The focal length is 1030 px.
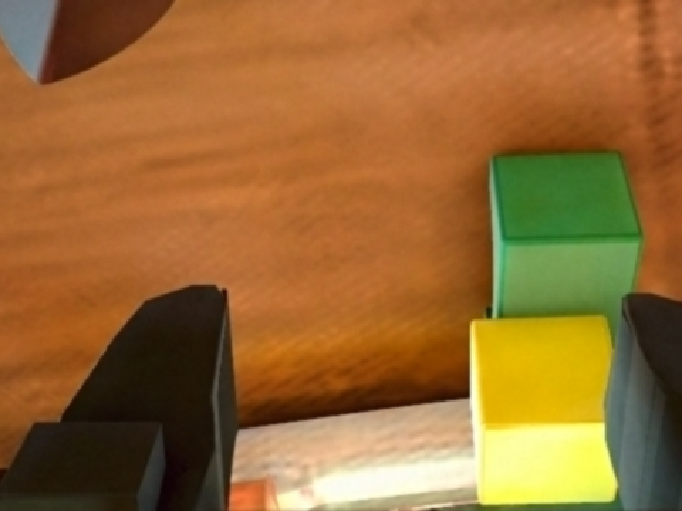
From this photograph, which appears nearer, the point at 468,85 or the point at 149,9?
the point at 149,9

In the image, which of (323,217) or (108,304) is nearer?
(323,217)

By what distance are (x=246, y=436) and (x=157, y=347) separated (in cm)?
17.4

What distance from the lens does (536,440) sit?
21.0cm

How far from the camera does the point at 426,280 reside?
0.866 feet

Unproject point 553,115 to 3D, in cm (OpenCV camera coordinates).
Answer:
(4.7, -3.1, 22.7)

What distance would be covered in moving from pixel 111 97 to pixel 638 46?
0.11 metres

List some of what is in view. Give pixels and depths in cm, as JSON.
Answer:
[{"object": "green block", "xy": [563, 267], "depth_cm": 21.8}]

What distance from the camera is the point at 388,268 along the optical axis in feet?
0.86

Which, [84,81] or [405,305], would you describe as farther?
[405,305]

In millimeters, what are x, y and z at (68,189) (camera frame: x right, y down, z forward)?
(-64, -16, 246)

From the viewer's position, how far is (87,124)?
0.764ft

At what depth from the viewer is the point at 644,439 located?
0.12 metres

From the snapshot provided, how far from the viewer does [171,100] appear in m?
0.23

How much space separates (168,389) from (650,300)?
65 millimetres

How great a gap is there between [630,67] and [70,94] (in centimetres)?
12.1

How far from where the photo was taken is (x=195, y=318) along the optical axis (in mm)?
133

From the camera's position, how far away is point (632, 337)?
0.432ft
